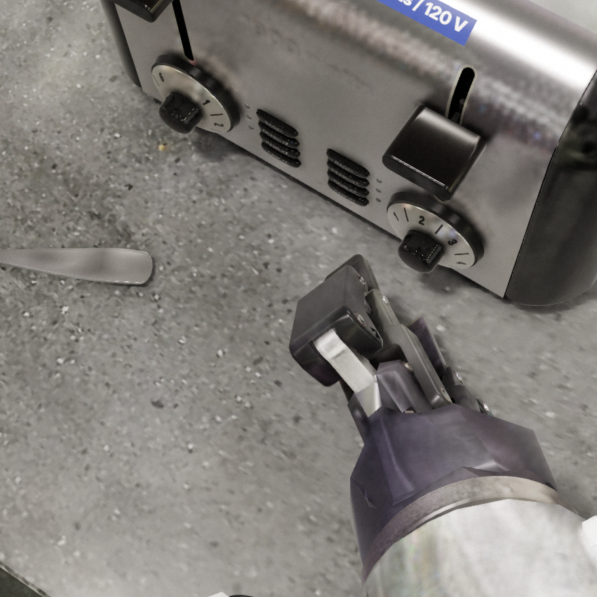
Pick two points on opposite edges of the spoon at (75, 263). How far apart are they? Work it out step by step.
Real size ≈ 1.6 cm
Edge pixels: (75, 278), (76, 248)
Size in the image = √((76 - 75)² + (278 - 248)²) = 30 px
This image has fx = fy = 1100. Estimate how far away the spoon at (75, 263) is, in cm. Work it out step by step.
Distance from the camera = focal length · real size / size in the image = 1100 · 1.6 / 30 = 58.7 cm
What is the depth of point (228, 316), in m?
0.555
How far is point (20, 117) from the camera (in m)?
0.601
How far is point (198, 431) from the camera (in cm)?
53.1
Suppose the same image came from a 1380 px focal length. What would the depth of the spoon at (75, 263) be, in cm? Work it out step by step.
Distance from the camera = focal length · real size / size in the image = 1380 · 1.6 / 30 = 73.6 cm
